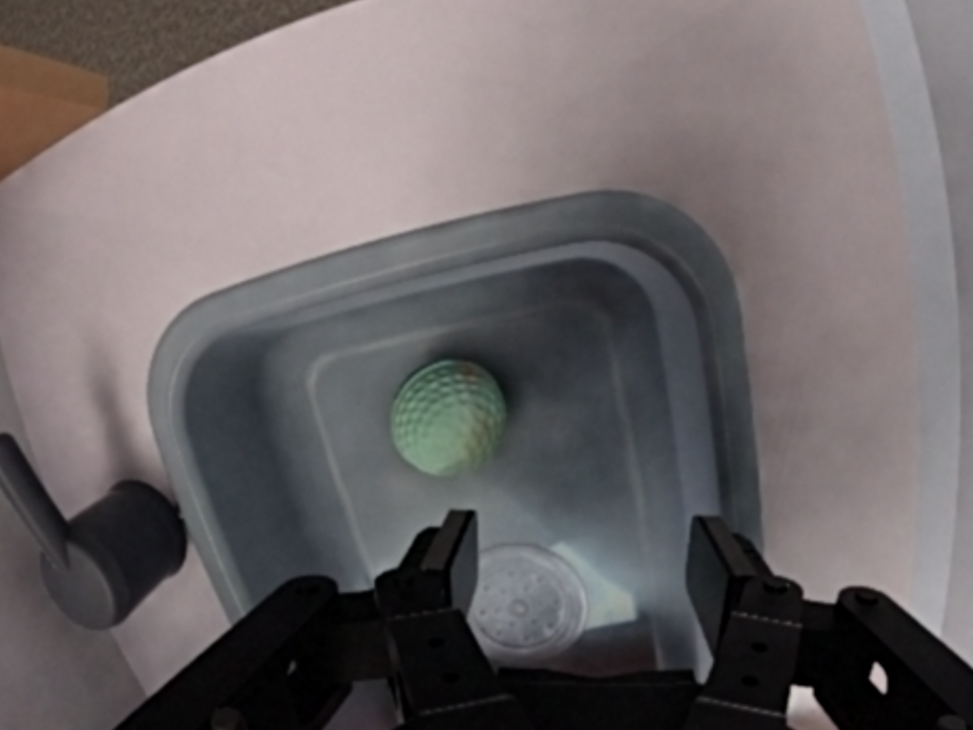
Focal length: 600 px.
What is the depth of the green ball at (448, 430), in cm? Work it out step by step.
Physical size: about 3.9 cm
Edge pixels: (448, 359), (448, 476)
Size in the image = 476 - 359 = 117 px
Depth = focal length * physical size / size in the image = 600 * 3.9 / 117 = 20.0 cm
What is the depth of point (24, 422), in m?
0.165
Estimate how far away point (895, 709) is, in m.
0.085
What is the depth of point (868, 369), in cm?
16.2
